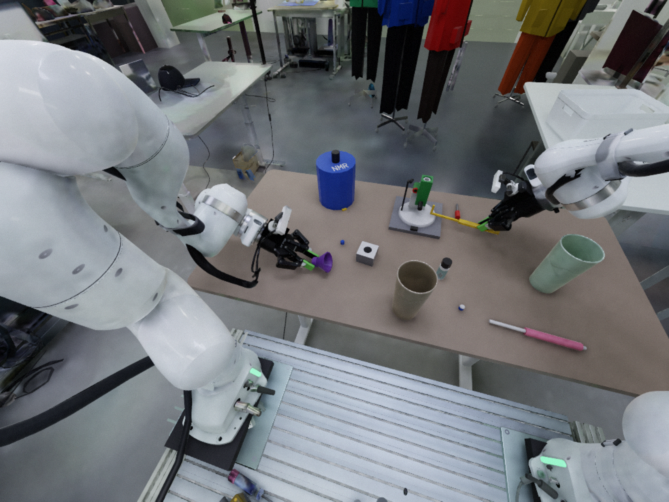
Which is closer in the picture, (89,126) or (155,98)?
(89,126)

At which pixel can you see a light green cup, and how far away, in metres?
[579,249], 0.656 metres

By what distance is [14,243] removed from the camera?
0.217 meters

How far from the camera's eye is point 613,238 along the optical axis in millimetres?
833

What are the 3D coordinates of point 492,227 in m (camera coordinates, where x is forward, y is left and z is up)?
(0.761, -0.466, 0.070)

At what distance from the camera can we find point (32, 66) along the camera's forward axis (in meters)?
0.190

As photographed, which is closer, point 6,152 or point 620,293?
point 6,152

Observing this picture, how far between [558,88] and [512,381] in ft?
5.739

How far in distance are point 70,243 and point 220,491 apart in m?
0.679

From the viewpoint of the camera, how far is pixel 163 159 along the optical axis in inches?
15.16

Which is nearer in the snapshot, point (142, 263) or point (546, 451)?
point (142, 263)

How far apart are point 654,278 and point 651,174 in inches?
59.93

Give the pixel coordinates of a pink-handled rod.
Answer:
(562, 340)

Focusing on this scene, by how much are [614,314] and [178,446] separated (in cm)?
114.1

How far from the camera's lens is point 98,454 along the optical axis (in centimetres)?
123.7

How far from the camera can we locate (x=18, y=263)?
223 mm

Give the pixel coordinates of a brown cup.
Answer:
(411,286)

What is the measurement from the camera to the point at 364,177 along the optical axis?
2.551m

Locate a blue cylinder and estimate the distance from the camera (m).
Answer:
(331, 186), 0.875 m

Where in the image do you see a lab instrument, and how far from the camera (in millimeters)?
(418,218), 882 millimeters

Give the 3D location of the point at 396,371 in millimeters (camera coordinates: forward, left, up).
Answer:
(761, -182, -355)

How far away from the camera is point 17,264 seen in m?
0.223
